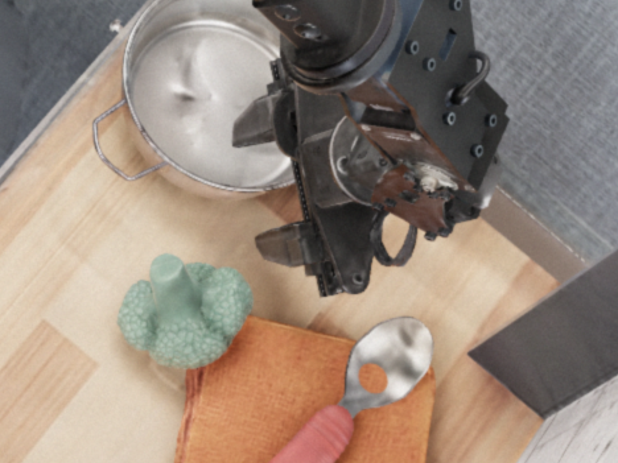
Query: I want to know how far the green toy at (174, 298) is from the camera. Use m. Round it.
Result: 1.03 m
Query: In three-dimensional space, how far apart are the green toy at (174, 298) and the point at (98, 102) (m)? Round it.
Result: 0.11 m
Query: From the camera, how far is the point at (93, 186) (m)? Round it.
Result: 1.08 m
Query: The point at (392, 96) is how far from the point at (110, 58) (m)? Round it.
Result: 0.26 m
